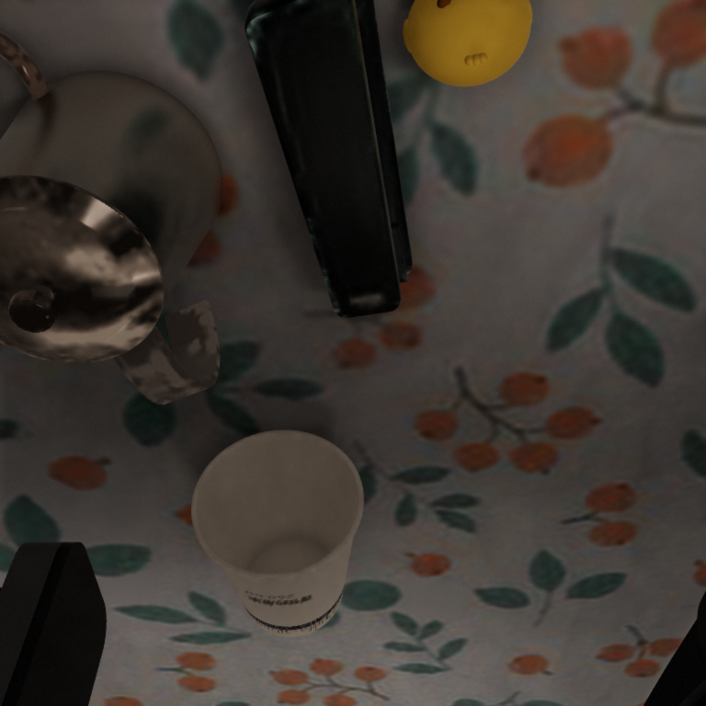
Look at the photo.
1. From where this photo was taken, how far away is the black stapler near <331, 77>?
22.1 centimeters.
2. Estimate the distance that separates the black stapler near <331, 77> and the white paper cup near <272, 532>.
26.1 centimeters.
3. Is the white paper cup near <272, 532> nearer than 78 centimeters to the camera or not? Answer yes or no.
Yes.
